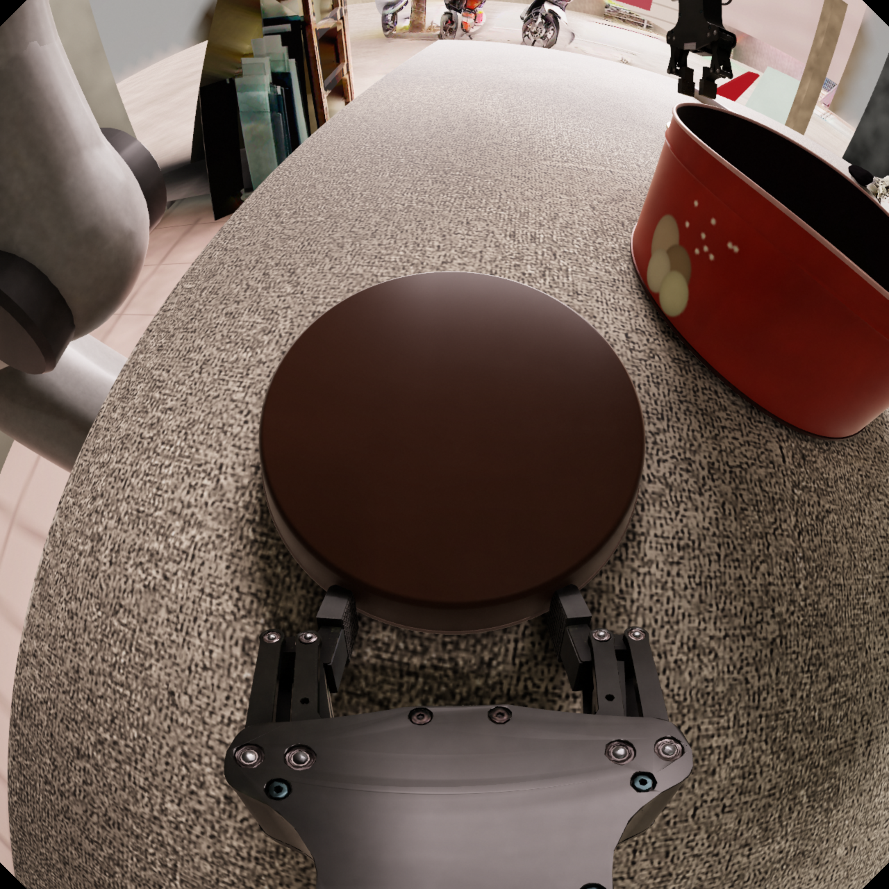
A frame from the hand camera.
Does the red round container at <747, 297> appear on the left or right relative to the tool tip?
right
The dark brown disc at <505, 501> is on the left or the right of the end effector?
right
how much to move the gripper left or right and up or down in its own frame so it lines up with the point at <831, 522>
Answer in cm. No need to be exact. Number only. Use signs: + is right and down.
[19, -1]
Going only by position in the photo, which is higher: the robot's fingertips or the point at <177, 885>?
the robot's fingertips
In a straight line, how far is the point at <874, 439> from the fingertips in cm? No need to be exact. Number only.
28
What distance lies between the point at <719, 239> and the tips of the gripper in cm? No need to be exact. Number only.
18
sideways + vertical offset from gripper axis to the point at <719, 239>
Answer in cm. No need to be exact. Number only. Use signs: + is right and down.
[12, -13]
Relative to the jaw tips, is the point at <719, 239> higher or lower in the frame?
higher
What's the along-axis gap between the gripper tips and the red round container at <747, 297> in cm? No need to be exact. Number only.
4
